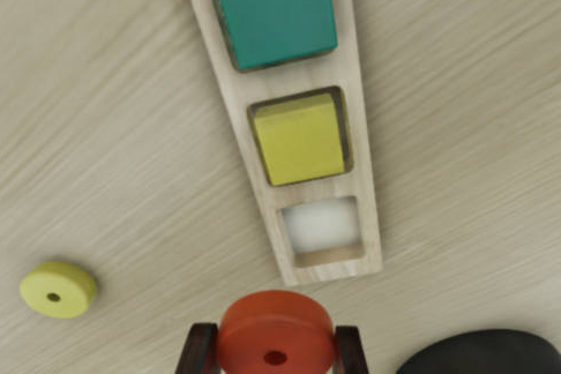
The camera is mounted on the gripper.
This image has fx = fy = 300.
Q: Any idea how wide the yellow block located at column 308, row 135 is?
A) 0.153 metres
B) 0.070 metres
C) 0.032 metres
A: C)
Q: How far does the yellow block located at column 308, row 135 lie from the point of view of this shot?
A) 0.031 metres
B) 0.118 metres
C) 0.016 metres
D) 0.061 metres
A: B)
